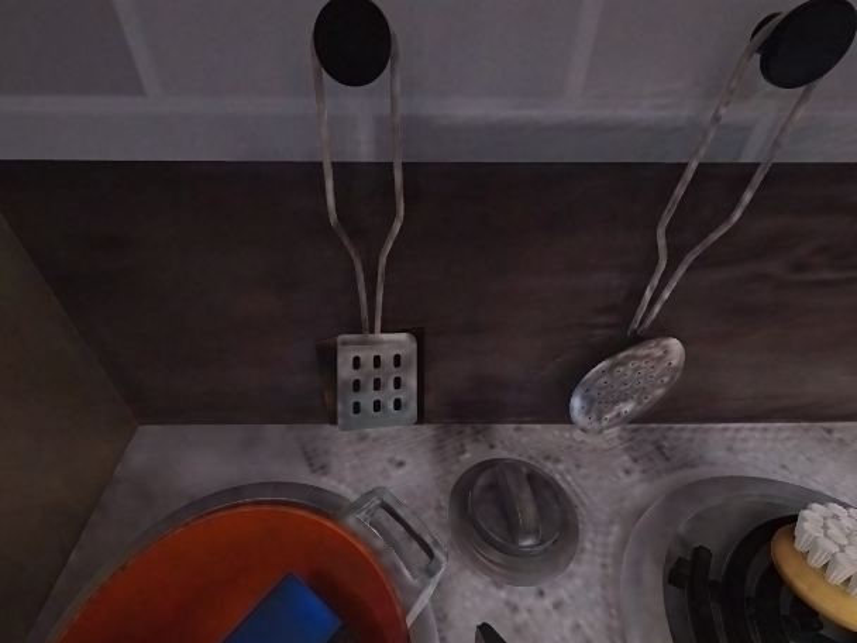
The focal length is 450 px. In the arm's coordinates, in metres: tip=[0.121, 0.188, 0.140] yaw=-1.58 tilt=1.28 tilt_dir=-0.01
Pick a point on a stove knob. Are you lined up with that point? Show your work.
Stove knob: at (532, 512)
Spot straight below the gripper: below the picture
Gap right in the picture ≈ 0.047 m
Gap up in the picture ≈ 0.051 m
Picture right, in the arm's axes = (cos(yaw), sin(yaw)) = (cos(-1.58), sin(-1.58)) = (-0.009, -1.000)
Picture up, in the arm's axes = (-sin(yaw), cos(yaw)) = (1.000, -0.009)
Move = gap right * picture right + gap up * picture up = 0.047 * (-0.009, -1.000) + 0.051 * (1.000, -0.009) = (0.051, -0.047) m
New position = tip + move = (0.121, 0.188) + (0.051, -0.047) = (0.172, 0.141) m
Length of the move = sqrt(0.051^2 + (-0.047)^2) = 0.069 m
Lined up (within 0.02 m)? 0.069 >= 0.02, so no
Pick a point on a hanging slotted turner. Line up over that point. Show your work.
Hanging slotted turner: at (378, 341)
Spot straight below the gripper: below the picture
Gap right in the picture ≈ -0.013 m
Gap up in the picture ≈ 0.096 m
Picture right, in the arm's axes = (cos(yaw), sin(yaw)) = (cos(-1.58), sin(-1.58)) = (-0.009, -1.000)
Picture up, in the arm's axes = (-sin(yaw), cos(yaw)) = (1.000, -0.009)
Move = gap right * picture right + gap up * picture up = -0.013 * (-0.009, -1.000) + 0.096 * (1.000, -0.009) = (0.096, 0.012) m
New position = tip + move = (0.121, 0.188) + (0.096, 0.012) = (0.217, 0.200) m
Length of the move = sqrt(0.096^2 + 0.012^2) = 0.097 m
Lined up already (within 0.02 m)? 0.097 >= 0.02, so no
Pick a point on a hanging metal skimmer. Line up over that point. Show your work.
Hanging metal skimmer: at (594, 378)
Spot straight below the gripper: below the picture
Gap right in the picture ≈ 0.071 m
Gap up in the picture ≈ 0.089 m
Picture right, in the arm's axes = (cos(yaw), sin(yaw)) = (cos(-1.58), sin(-1.58)) = (-0.009, -1.000)
Picture up, in the arm's axes = (-sin(yaw), cos(yaw)) = (1.000, -0.009)
Move = gap right * picture right + gap up * picture up = 0.071 * (-0.009, -1.000) + 0.089 * (1.000, -0.009) = (0.088, -0.072) m
New position = tip + move = (0.121, 0.188) + (0.088, -0.072) = (0.209, 0.116) m
Length of the move = sqrt(0.088^2 + (-0.072)^2) = 0.114 m
Lined up already (within 0.02 m)? 0.114 >= 0.02, so no
